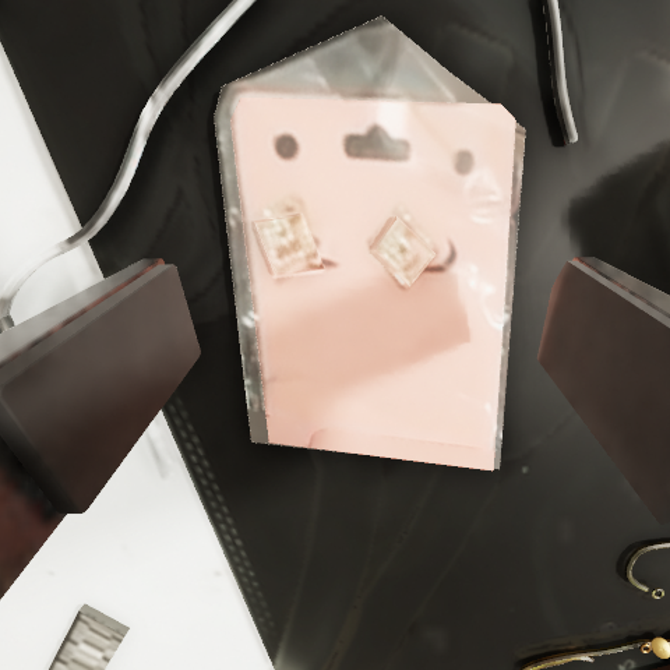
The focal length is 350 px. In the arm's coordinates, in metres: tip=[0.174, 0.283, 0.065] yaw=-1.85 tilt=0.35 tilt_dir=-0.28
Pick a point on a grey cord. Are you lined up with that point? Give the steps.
Grey cord: at (90, 228)
Spot straight below the gripper: (366, 302)
Gap right in the image ≈ -0.077 m
Gap up in the image ≈ 0.021 m
Image right, in the arm's axes = (cos(yaw), sin(yaw)) = (cos(-1.85), sin(-1.85)) = (-0.276, -0.961)
Image up, in the arm's axes = (-sin(yaw), cos(yaw)) = (0.961, -0.276)
Move = gap right × image right + gap up × image up = -0.077 × (-0.276, -0.961) + 0.021 × (0.961, -0.276) = (0.041, 0.068) m
Goal = tip + move = (0.174, 0.283) + (0.041, 0.068) = (0.215, 0.351) m
Length of the move = √(0.041² + 0.068²) = 0.079 m
Lined up (within 0.02 m)? 0.079 ≥ 0.02, so no
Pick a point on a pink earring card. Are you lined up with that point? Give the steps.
Pink earring card: at (363, 119)
Spot straight below the gripper: (366, 302)
Gap right in the image ≈ 0.000 m
Gap up in the image ≈ 0.048 m
Image right, in the arm's axes = (cos(yaw), sin(yaw)) = (cos(-1.85), sin(-1.85)) = (-0.276, -0.961)
Image up, in the arm's axes = (-sin(yaw), cos(yaw)) = (0.961, -0.276)
Move = gap right × image right + gap up × image up = 0.000 × (-0.276, -0.961) + 0.048 × (0.961, -0.276) = (0.046, -0.013) m
Goal = tip + move = (0.174, 0.283) + (0.046, -0.013) = (0.220, 0.270) m
Length of the move = √(0.046² + (-0.013)²) = 0.048 m
Lined up (within 0.02 m)? 0.048 ≥ 0.02, so no
